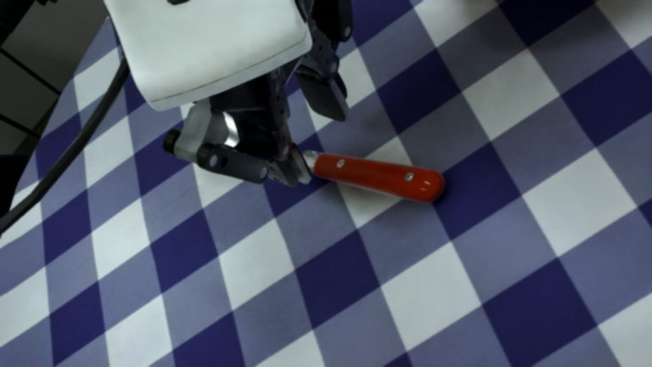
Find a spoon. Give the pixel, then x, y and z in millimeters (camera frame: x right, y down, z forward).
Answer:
(337,166), at (6, -9, 612)

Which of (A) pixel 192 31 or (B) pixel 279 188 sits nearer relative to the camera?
(A) pixel 192 31

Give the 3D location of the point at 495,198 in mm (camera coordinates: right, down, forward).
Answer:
(81, 7, 552)

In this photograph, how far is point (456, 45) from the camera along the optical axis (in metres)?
0.63

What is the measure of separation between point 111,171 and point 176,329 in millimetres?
165

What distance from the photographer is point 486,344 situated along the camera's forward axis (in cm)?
50.5

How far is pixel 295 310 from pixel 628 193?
0.18m

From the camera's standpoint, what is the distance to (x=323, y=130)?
655 millimetres

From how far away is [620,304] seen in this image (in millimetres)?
479

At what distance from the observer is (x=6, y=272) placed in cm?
75.4

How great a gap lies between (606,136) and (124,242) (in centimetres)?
30.7

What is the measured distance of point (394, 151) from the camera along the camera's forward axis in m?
0.61

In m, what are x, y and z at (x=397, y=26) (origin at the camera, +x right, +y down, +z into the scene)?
(0.042, -0.091, 0.673)

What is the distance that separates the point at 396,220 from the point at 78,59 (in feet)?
5.68

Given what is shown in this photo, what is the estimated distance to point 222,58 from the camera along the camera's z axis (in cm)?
40.2

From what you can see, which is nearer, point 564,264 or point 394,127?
point 564,264

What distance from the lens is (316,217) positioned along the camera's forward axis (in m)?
0.62

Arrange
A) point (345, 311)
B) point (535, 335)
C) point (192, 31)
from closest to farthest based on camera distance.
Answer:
point (192, 31), point (535, 335), point (345, 311)
